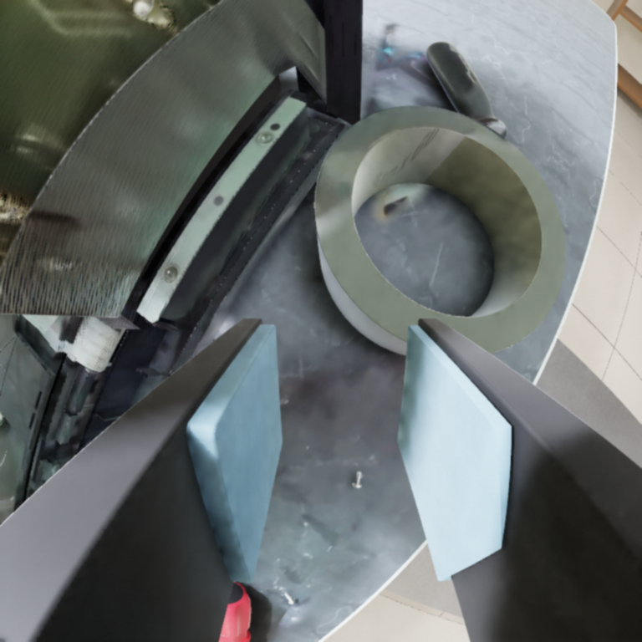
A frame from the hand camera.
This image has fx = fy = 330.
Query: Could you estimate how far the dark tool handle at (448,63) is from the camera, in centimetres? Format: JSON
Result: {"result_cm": 16.8}
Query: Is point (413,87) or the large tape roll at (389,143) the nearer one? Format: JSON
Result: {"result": "large tape roll at (389,143)"}
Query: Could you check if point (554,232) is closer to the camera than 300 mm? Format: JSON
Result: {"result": true}
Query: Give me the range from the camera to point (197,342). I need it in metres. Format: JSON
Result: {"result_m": 0.150}
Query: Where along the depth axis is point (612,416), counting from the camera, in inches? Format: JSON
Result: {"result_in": 17.6}
